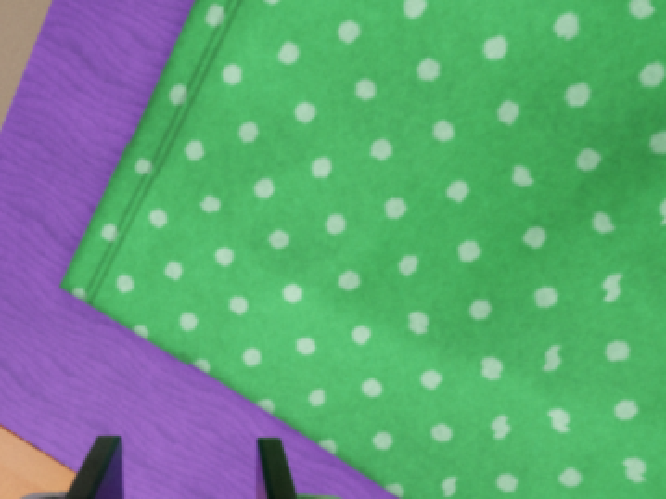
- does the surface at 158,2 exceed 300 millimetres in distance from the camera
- No
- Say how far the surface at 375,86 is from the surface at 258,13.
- 58 millimetres
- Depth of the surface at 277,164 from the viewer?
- 253 millimetres
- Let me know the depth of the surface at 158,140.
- 251 millimetres
